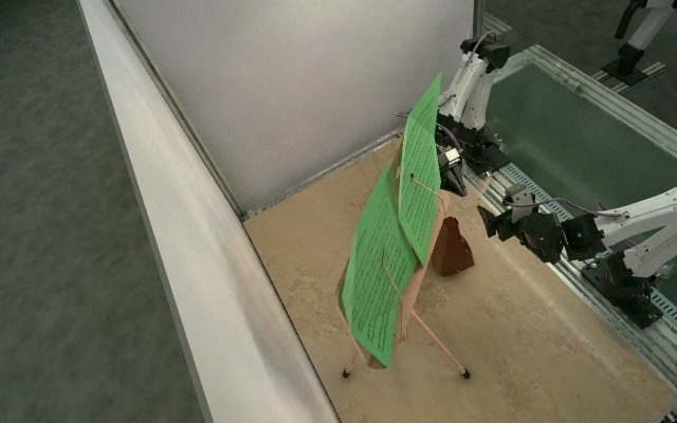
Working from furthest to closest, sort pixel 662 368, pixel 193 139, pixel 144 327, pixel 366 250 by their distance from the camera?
pixel 144 327
pixel 193 139
pixel 662 368
pixel 366 250

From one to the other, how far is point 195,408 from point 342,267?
112.5 centimetres

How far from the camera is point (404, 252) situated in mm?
818

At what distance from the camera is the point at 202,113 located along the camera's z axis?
1.33 m

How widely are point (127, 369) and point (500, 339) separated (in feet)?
5.89

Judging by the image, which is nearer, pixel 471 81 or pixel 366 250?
pixel 366 250

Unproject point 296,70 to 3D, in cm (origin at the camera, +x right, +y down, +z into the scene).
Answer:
(-12.6, -42.6, 139.1)

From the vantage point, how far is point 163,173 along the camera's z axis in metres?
0.58

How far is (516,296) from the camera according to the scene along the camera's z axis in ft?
4.10

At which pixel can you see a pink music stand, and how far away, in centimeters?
(440, 215), 93.4 centimeters

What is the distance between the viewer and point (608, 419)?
104.3 centimetres

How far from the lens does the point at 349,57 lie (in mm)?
1455

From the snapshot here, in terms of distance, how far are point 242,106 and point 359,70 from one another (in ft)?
1.32

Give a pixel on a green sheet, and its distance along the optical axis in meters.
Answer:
(418, 221), 0.847 meters

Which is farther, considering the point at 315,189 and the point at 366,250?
the point at 315,189

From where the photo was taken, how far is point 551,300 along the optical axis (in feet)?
4.02

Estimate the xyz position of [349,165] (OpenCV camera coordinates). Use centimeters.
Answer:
(4.0, -16.5, 165.3)

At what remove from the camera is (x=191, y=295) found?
389 millimetres

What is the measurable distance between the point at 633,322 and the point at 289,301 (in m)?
0.91
